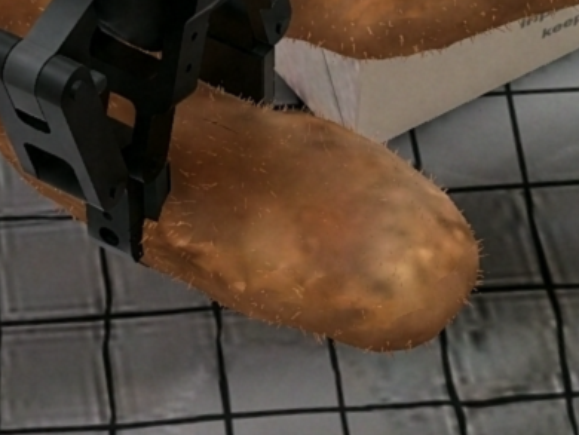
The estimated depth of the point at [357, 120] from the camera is 91.3 cm.
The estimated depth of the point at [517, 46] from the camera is 93.9 cm.
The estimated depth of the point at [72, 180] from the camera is 64.1 cm.
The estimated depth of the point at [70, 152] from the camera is 62.0 cm.
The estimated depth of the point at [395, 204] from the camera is 66.8 cm.
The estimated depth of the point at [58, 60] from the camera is 60.0 cm.
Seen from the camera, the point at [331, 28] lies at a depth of 73.7 cm.
